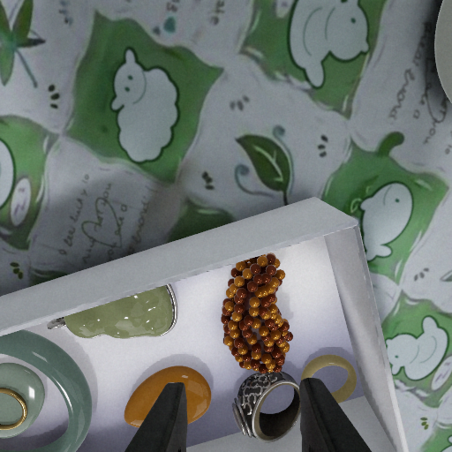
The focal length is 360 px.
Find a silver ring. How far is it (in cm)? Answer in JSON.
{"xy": [288, 419], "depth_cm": 15.2}
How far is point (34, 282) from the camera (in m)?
0.15
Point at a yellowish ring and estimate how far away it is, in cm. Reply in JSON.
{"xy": [313, 365], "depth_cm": 14.7}
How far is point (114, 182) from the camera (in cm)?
13.7
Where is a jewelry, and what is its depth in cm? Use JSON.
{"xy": [23, 418], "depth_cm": 14.7}
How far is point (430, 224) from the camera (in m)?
0.14
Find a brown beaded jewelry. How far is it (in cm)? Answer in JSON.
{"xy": [246, 303], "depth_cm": 13.4}
